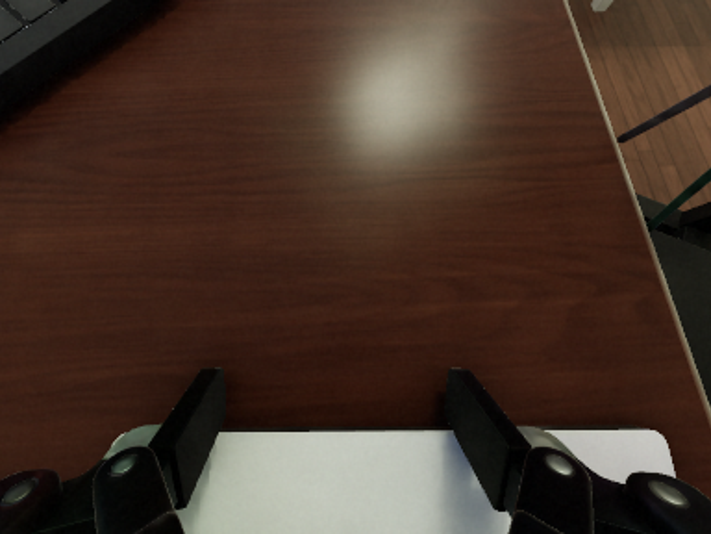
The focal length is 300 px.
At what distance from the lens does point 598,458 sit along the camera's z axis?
0.117m

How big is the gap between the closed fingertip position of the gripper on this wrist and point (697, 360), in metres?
0.953

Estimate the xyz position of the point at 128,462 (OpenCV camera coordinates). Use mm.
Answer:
(-53, 44, 62)

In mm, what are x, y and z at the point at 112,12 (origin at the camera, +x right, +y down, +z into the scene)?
(-129, -132, 140)

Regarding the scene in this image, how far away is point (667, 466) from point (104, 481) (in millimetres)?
175

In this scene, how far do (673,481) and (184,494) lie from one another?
0.116 meters

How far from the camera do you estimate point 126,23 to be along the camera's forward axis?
148 millimetres

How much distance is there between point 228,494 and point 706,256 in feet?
3.605

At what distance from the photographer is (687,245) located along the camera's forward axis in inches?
31.49

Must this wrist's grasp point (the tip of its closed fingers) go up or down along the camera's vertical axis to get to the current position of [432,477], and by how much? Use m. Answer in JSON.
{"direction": "down", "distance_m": 0.030}

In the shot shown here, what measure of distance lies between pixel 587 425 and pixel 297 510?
11.4 centimetres

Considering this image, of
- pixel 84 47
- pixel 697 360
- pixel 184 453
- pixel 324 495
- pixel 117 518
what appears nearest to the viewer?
pixel 117 518

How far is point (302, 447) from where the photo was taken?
0.105 m

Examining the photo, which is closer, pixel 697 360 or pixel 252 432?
pixel 252 432

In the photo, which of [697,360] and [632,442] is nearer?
[632,442]

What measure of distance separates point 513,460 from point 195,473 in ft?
0.290

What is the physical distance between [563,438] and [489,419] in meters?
0.048

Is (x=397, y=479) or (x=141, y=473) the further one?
(x=397, y=479)

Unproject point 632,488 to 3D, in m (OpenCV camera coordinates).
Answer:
(0.058, 0.048, 0.072)

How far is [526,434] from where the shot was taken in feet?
0.297

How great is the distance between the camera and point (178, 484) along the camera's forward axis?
2.92 inches

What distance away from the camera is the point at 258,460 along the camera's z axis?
0.333ft

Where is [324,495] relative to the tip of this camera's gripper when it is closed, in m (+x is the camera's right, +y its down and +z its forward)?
(-0.001, 0.036, -0.025)

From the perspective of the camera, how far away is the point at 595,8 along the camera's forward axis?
1320mm

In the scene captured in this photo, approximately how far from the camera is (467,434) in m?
0.102

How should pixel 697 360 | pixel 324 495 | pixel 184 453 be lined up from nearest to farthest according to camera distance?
pixel 184 453, pixel 324 495, pixel 697 360

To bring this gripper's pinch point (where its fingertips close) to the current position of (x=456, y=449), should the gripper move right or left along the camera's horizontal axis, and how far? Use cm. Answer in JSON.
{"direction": "right", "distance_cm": 4.5}
